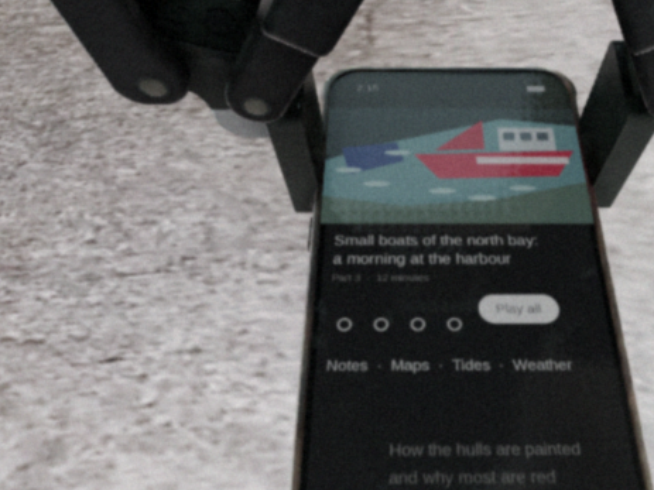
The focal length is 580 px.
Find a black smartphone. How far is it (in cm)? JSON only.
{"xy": [461, 353], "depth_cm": 12.6}
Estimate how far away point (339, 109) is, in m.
0.160
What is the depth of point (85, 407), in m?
0.213
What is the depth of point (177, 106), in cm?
28.8
